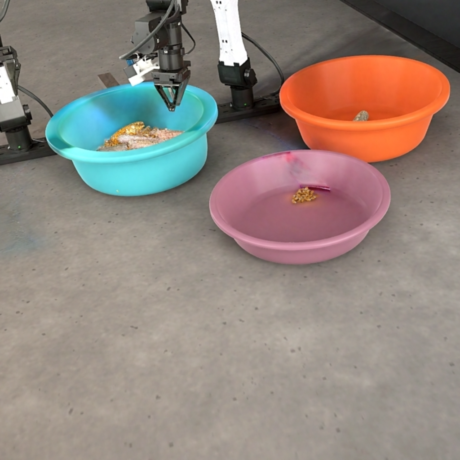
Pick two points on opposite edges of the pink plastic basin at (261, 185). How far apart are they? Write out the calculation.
Physical span ≈ 35.9 cm
Edge pixels: (209, 207), (388, 207)
Span in the image = 388 − 209 = 179 px
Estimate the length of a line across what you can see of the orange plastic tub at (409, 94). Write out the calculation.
Physical span ≈ 36.1 cm
Edge pixels: (283, 108), (441, 108)
Span in the image = 441 − 283 = 158 px
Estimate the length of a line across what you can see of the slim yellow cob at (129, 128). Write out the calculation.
Physical span ≈ 10.5 cm
Edge pixels: (109, 141), (142, 121)
Span in the image = √((142 − 109)² + (141 − 121)²) = 39 px
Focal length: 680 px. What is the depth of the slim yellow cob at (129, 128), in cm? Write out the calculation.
Distance from the camera = focal length × physical span ÷ span in the image = 680 × 10.5 ÷ 39 = 183.1 cm
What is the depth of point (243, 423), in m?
1.04
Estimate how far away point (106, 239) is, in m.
1.49
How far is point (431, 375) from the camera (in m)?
1.07
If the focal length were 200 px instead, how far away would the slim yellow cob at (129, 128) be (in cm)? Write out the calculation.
Distance from the camera = focal length × physical span ÷ span in the image = 200 × 10.5 ÷ 39 = 53.8 cm
